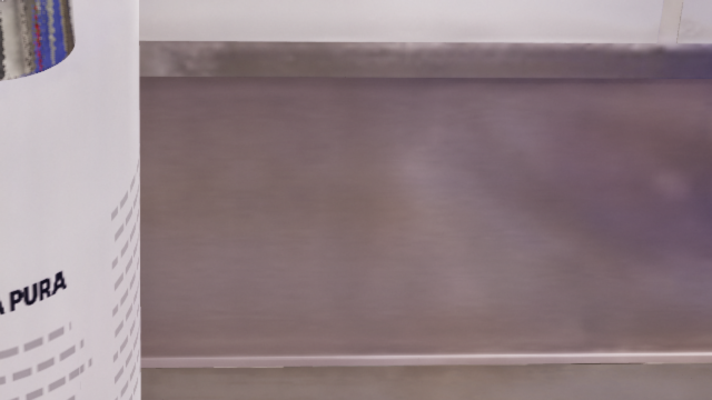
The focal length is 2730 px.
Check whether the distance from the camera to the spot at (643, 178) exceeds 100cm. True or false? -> false
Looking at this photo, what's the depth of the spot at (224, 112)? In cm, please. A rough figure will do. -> 62cm
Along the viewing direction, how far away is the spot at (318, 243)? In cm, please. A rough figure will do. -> 65cm
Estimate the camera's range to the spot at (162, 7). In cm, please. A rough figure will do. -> 60cm
